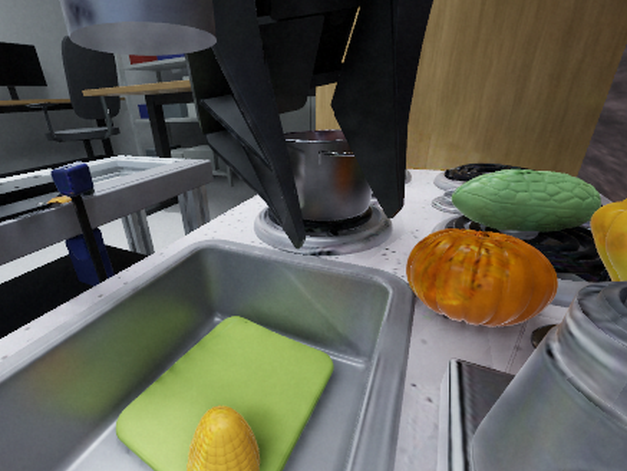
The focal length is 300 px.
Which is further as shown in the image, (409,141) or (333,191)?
(409,141)

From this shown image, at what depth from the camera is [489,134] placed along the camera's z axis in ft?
1.539

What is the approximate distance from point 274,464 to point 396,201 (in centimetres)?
14.8

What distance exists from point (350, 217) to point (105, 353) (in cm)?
20.4

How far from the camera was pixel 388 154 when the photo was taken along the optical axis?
139mm

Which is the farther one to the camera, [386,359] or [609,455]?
[386,359]

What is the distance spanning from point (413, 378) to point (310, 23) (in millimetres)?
162

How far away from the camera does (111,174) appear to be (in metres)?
0.558

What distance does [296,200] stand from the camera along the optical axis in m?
0.120

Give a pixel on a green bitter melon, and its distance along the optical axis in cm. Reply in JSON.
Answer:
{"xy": [563, 196], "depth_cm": 22.2}

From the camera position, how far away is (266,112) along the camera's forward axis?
10.6cm

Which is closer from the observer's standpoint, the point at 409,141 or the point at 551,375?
the point at 551,375

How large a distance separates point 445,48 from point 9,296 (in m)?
0.713

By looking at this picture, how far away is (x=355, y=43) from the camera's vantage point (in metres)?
0.142

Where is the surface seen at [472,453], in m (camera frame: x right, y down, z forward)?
(0.045, 0.064, 0.096)

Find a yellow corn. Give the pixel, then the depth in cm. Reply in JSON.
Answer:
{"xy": [218, 468], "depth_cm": 13.6}

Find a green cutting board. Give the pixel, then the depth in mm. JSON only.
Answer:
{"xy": [258, 382], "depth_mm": 201}

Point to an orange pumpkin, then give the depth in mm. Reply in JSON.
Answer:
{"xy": [511, 287], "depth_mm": 146}

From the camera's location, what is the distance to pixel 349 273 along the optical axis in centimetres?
21.7

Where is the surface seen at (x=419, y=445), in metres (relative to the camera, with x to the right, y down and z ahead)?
(0.037, 0.077, 0.117)

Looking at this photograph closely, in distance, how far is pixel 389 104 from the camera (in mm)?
130
